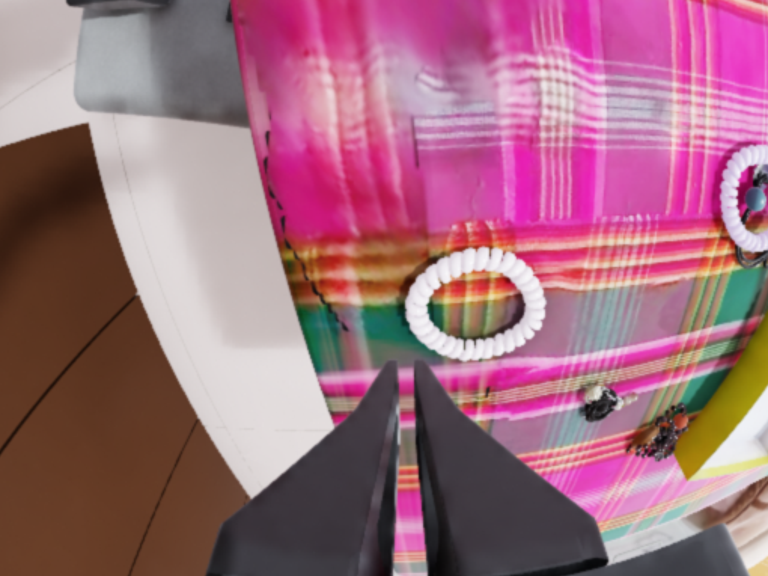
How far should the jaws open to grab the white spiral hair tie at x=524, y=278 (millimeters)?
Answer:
It's about 57 millimeters across.
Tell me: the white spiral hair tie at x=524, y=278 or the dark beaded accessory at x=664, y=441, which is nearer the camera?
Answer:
The white spiral hair tie is in front.
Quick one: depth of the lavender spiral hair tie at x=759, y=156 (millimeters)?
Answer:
The depth is 118 millimeters.
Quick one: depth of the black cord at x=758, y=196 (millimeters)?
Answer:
The depth is 126 millimeters.
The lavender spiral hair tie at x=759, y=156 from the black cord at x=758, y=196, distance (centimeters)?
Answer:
My estimate is 2.0 centimeters.
